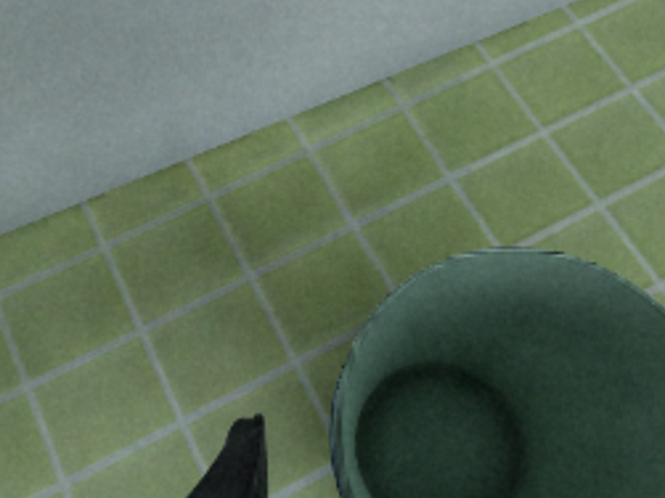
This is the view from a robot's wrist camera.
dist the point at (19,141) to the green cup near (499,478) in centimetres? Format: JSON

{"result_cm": 19.2}

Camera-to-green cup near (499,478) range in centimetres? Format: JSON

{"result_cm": 17.8}

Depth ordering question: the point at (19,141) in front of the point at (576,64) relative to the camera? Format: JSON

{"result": true}

